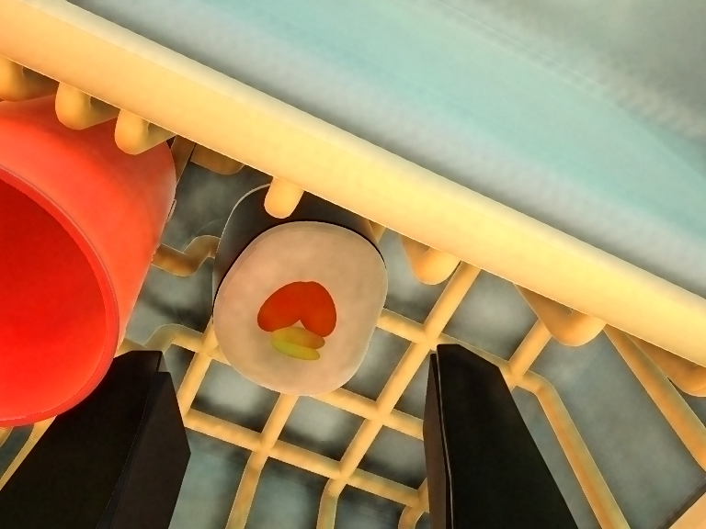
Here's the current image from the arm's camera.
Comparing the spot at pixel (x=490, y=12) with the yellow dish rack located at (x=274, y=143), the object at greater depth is the spot at pixel (x=490, y=12).
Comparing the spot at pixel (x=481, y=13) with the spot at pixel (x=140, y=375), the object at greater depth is the spot at pixel (x=481, y=13).
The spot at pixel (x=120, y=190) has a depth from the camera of 10 cm.
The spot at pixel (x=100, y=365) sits 9 cm from the camera.
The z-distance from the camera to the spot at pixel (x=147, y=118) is 9 cm.
